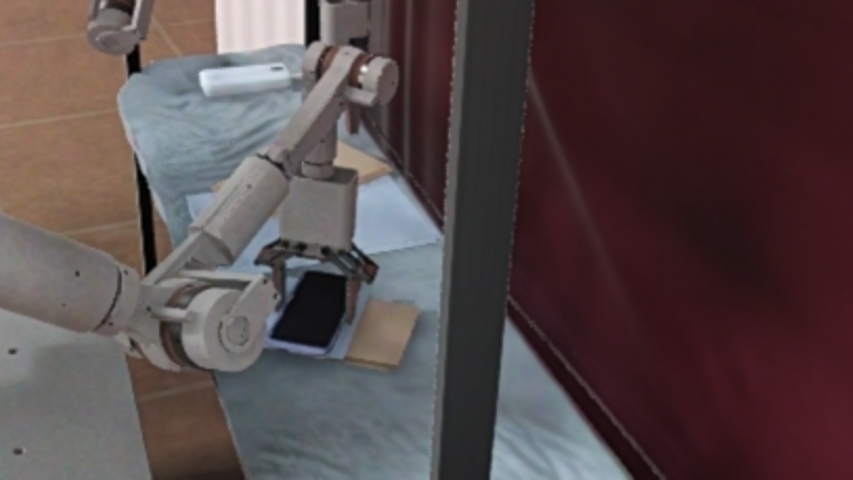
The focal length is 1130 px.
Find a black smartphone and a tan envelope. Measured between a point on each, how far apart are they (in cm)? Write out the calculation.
Black smartphone: pixel (302, 319), depth ~ 130.8 cm
Tan envelope: pixel (378, 328), depth ~ 132.0 cm
Gap across the image ~ 8.8 cm
Depth gap = 132.0 - 130.8 = 1.2 cm
Straight-line distance = sqrt(gap across the image**2 + depth gap**2) = sqrt(8.8**2 + 1.2**2) = 8.9 cm
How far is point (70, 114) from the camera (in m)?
2.939
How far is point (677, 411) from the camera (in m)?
1.555
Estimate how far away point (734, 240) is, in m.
1.392
